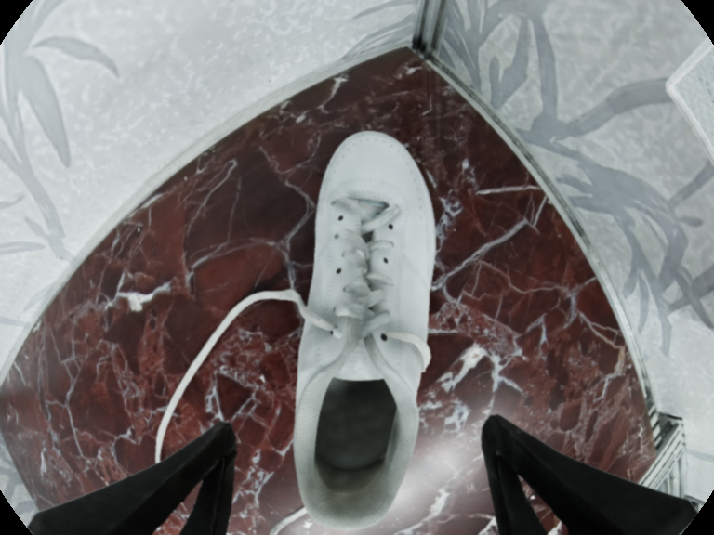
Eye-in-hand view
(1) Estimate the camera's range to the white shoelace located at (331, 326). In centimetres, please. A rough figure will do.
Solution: Its depth is about 13 centimetres.
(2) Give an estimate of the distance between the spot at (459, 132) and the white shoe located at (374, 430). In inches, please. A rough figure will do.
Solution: That's roughly 12 inches.
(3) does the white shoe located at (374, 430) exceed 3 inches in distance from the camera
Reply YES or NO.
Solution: YES
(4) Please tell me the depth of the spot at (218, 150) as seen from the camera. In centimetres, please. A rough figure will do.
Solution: Its depth is about 27 centimetres.
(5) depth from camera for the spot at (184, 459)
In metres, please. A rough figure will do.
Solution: Somewhere near 0.06 metres.
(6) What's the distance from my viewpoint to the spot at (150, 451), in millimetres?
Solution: Depth: 218 millimetres.
